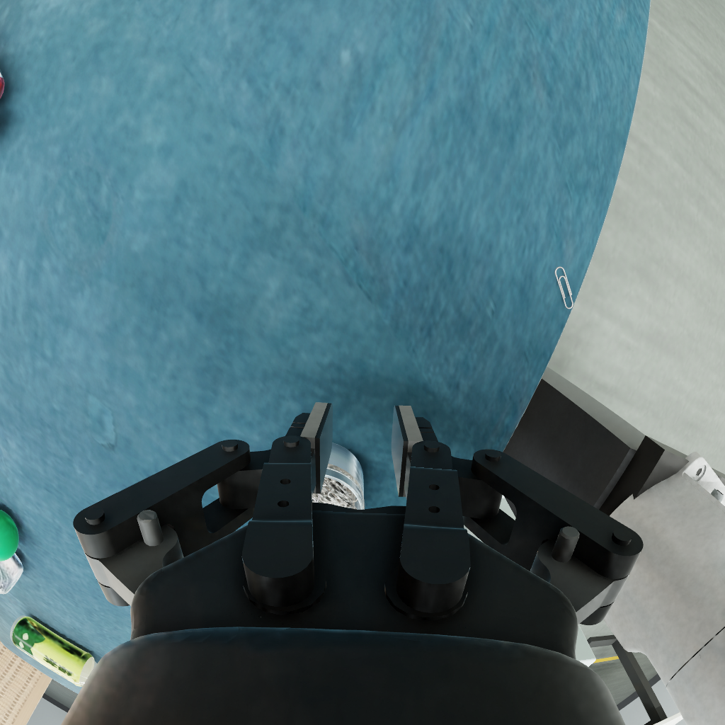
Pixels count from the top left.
(1) What is the depth value of the yellow green drink bottle at (54, 650)? Use a full sentence.
Solution: The camera is separated from the yellow green drink bottle at (54, 650) by 31.1 cm.
(2) Which is nearest the camera out of the point at (575, 487) and the point at (709, 444)? Use a full sentence.
Solution: Of the point at (575, 487) and the point at (709, 444), the one in front from the camera's view is the point at (575, 487).
(3) How far is the yellow green drink bottle at (54, 650) from the point at (578, 499)? Use a full sentence.
Solution: The point at (578, 499) lies at a distance from the yellow green drink bottle at (54, 650) of about 69.9 cm.
(4) between the point at (647, 166) and the point at (46, 81) which is further from camera
Use a full sentence.
Solution: Looking at the point at (647, 166) and the point at (46, 81), the one further back is the point at (647, 166).
(5) Determine whether the point at (488, 394) is located at a distance greater than 14 cm from the camera.
Solution: yes
